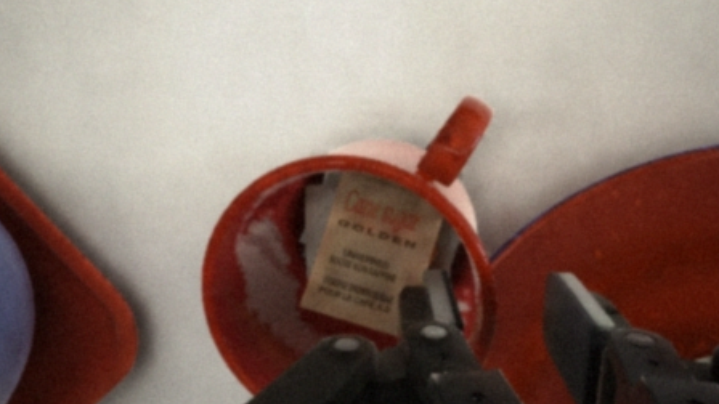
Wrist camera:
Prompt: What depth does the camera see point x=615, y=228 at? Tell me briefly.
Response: The z-distance from the camera to point x=615, y=228 is 0.215 meters.

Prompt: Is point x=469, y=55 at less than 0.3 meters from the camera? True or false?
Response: True

